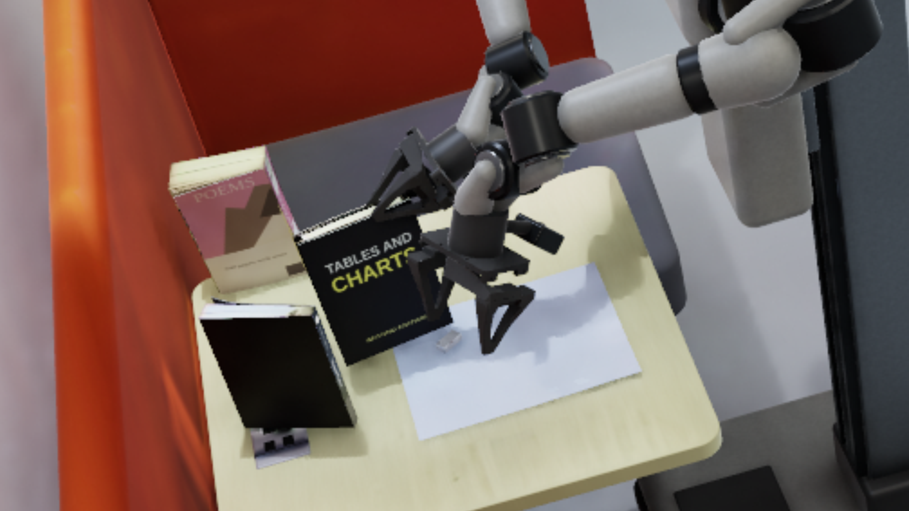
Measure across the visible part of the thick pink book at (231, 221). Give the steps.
Real span ≈ 13.0 cm
Edges: (193, 236), (285, 200)
Apparent span = √((285 − 193)² + (236 − 200)²) = 99 px
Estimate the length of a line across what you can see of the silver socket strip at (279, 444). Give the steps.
Real span ≈ 7.0 cm
Edges: (252, 449), (308, 439)
Apparent span = √((308 − 252)² + (449 − 439)²) = 57 px
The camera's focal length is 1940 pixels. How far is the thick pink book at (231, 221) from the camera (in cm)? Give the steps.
Distance = focal length × real span ÷ apparent span = 1940 × 13.0 ÷ 99 = 254.7 cm
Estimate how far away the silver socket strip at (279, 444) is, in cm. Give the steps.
Distance = focal length × real span ÷ apparent span = 1940 × 7.0 ÷ 57 = 238.2 cm
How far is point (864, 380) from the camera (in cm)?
256.6
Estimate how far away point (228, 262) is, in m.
2.58
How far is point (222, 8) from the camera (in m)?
3.18
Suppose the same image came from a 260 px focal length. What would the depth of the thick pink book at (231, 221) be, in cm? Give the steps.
Distance = focal length × real span ÷ apparent span = 260 × 13.0 ÷ 99 = 34.1 cm
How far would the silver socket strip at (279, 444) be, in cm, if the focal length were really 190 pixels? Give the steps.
Distance = focal length × real span ÷ apparent span = 190 × 7.0 ÷ 57 = 23.3 cm
